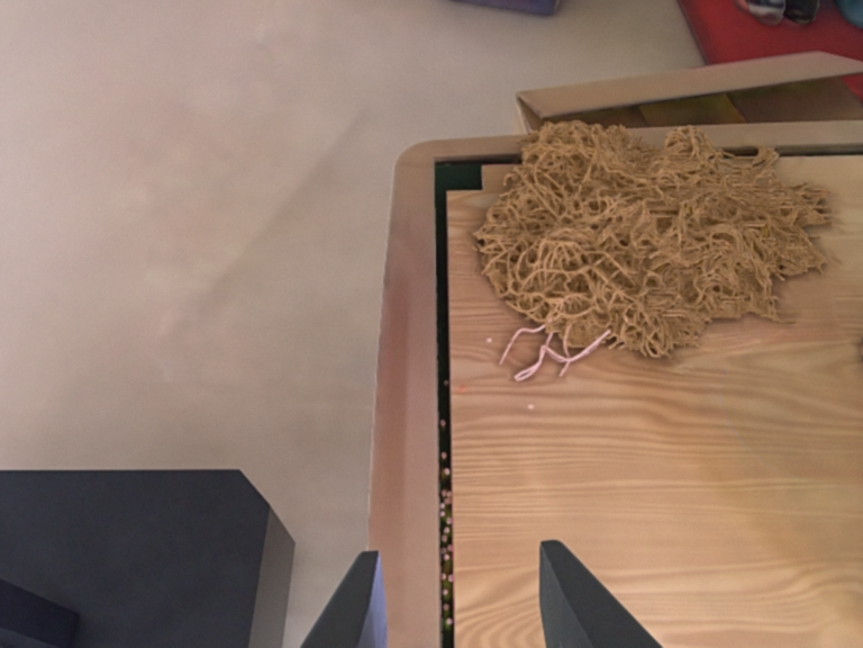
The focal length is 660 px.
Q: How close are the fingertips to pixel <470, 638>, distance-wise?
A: That's about 43.3 cm.
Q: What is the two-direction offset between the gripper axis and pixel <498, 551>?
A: To line the gripper up with pixel <498, 551> in its own frame, it should move 5.8 cm right and 30.6 cm down.
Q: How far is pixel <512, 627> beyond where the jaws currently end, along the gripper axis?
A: About 27.2 cm.
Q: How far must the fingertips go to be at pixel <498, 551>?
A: Around 44.7 cm, I'd say.
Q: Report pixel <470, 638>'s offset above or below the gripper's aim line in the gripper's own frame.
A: The gripper's vertical error to pixel <470, 638>, expressed in its own frame, is 33.9 cm down.
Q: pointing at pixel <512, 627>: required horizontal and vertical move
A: 6.5 cm right and 33.4 cm down, then it's aligned.
